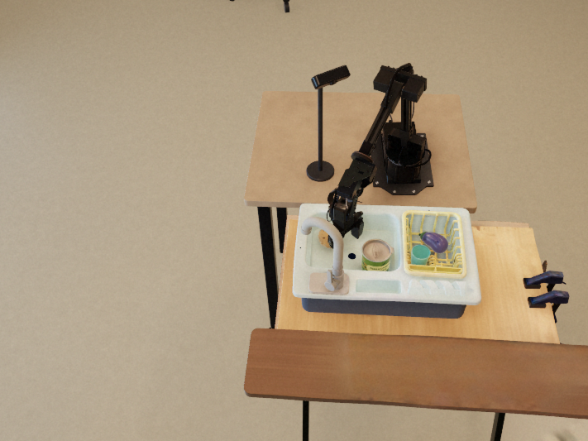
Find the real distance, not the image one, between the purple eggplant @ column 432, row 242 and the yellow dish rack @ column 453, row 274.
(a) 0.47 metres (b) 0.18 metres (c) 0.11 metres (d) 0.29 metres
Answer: c
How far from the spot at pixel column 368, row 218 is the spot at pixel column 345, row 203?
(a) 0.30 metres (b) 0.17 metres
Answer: b
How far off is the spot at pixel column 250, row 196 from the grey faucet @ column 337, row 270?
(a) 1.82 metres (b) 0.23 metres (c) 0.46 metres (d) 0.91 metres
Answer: c
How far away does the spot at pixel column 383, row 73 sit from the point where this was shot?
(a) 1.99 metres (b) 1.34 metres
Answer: b
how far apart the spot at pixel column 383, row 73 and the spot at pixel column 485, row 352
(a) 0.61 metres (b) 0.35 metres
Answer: a
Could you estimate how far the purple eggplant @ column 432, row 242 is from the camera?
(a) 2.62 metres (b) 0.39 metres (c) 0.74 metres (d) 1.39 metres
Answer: d
